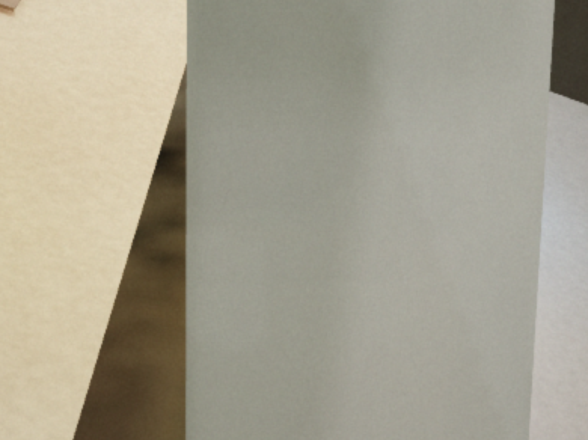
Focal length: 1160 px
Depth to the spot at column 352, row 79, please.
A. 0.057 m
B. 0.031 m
A
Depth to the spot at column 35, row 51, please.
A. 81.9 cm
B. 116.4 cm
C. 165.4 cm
B
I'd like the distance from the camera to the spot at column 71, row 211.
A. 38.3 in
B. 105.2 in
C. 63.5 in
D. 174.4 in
A
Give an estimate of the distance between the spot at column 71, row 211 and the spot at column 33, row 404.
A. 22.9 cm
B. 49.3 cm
A
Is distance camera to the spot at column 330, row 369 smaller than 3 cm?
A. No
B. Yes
A
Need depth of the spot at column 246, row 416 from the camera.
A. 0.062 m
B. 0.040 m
A
